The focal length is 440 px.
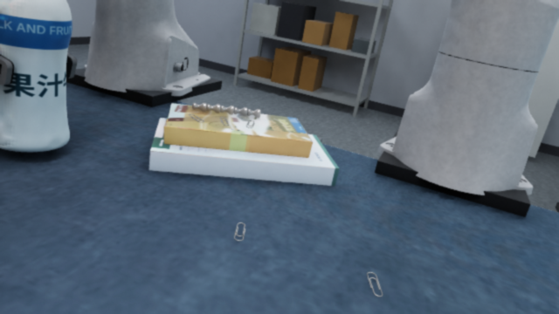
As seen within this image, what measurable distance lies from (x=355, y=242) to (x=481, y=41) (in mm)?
259

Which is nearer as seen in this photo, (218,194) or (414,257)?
(414,257)

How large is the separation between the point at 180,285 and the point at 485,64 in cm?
38.0

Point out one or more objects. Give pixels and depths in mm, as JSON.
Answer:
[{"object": "yellow box", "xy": [234, 138], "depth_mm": 462}]

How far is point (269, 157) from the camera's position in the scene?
1.533 feet

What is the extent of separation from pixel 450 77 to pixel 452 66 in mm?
12

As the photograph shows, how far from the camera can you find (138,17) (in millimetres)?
627

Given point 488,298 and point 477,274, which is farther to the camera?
point 477,274

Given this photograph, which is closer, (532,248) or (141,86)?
(532,248)

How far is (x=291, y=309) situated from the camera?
282 millimetres

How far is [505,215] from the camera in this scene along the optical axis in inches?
19.15

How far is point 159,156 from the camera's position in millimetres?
434

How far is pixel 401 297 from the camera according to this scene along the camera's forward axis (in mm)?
313

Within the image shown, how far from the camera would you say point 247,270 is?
31.2 cm

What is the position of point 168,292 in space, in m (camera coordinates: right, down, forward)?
(-0.070, 0.086, 0.277)

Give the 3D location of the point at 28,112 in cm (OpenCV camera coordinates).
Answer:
(-22.6, -4.0, 39.6)

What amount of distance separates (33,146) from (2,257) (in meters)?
0.15

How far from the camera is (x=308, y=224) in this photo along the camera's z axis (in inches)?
15.39
